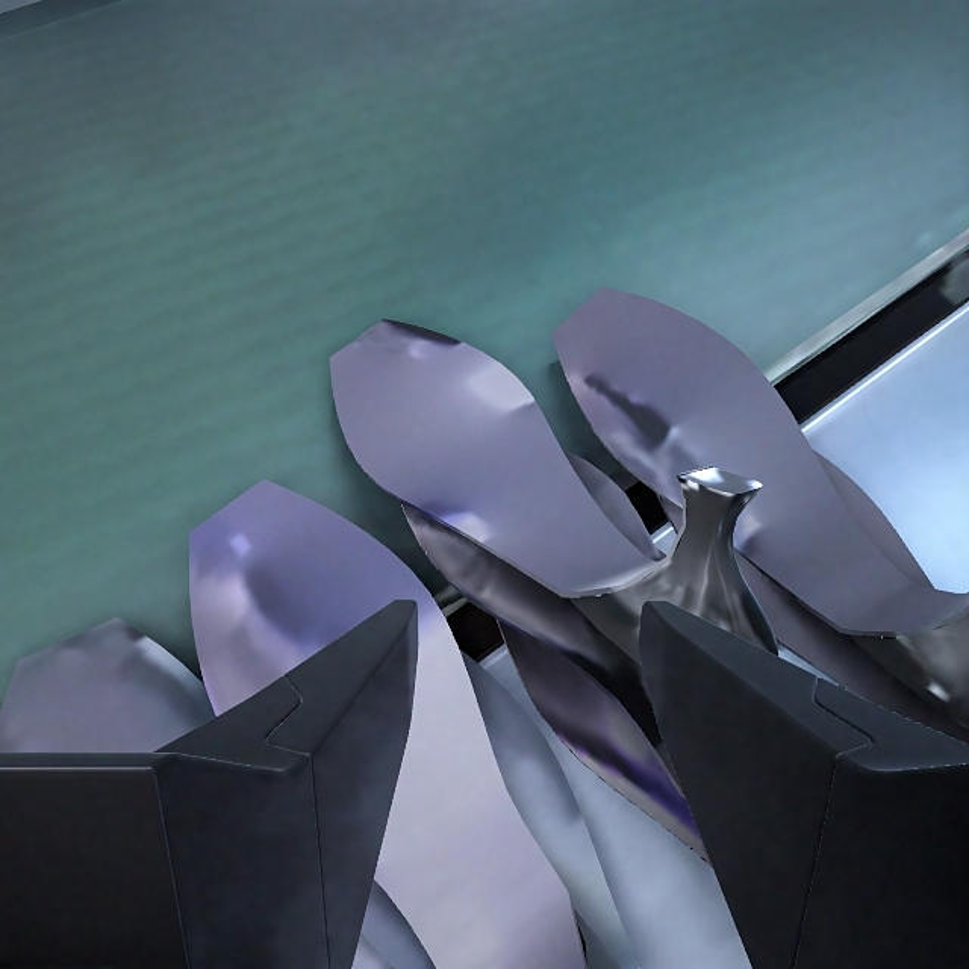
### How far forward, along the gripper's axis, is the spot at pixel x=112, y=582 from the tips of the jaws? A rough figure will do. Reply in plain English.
13 cm more.

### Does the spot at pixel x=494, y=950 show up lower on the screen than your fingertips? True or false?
True.

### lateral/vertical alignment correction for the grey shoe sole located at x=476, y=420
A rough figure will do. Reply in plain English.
Shift it 1 cm to the left and 1 cm up.

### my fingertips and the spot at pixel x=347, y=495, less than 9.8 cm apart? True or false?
false

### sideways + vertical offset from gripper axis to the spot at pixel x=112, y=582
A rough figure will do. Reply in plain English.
To line the gripper up with the spot at pixel x=112, y=582 in its own frame, it should move 16 cm to the left and 5 cm down.

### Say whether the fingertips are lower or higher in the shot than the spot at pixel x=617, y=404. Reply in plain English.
In the shot, the fingertips appear lower than the spot at pixel x=617, y=404.

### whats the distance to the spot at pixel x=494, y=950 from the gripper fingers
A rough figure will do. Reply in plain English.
Around 13 cm, I'd say.

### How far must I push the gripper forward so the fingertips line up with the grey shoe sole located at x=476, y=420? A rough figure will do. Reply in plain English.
16 cm forward.

